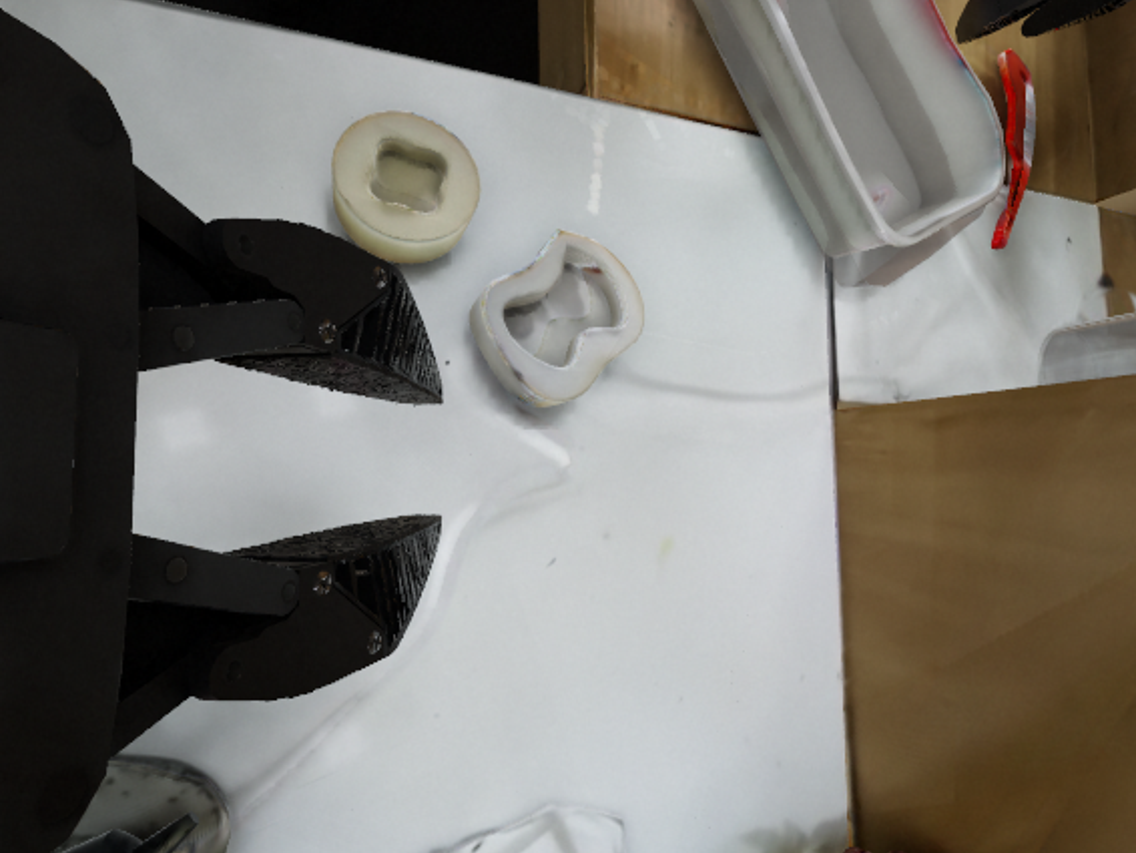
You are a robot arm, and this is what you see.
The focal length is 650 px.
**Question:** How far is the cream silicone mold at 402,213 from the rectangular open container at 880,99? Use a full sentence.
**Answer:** The segment joining the cream silicone mold at 402,213 and the rectangular open container at 880,99 has a length of 12.6 inches.

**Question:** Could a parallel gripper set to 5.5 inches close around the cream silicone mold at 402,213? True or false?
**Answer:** true

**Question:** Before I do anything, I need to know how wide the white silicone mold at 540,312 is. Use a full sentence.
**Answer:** From the image, the width of the white silicone mold at 540,312 is estimated at 3.5 inches.

